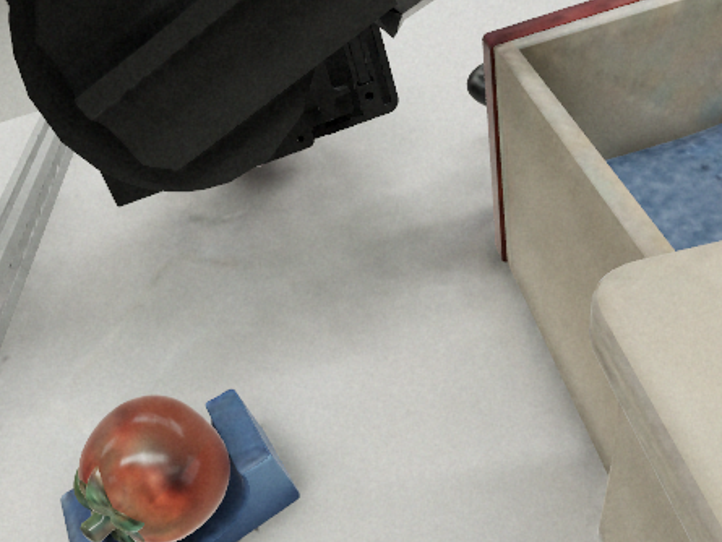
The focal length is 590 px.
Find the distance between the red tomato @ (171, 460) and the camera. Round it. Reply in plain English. The z-distance from the camera to the red tomato @ (171, 460) is 6 inches.
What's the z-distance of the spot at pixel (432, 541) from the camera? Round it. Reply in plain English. The spot at pixel (432, 541) has a depth from the camera of 7 inches.
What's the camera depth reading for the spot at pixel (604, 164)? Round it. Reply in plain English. In this image, the depth of the spot at pixel (604, 164) is roughly 5 inches.
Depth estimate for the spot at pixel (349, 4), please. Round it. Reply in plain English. From the lens, the spot at pixel (349, 4) is about 4 inches away.
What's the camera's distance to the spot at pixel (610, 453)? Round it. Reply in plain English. From the lens, the spot at pixel (610, 453) is about 6 inches away.
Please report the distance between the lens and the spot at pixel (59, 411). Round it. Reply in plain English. In this image, the depth of the spot at pixel (59, 411) is roughly 9 inches.
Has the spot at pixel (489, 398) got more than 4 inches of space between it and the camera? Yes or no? yes
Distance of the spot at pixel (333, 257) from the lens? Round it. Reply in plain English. From where the picture was taken, the spot at pixel (333, 257) is about 10 inches away.
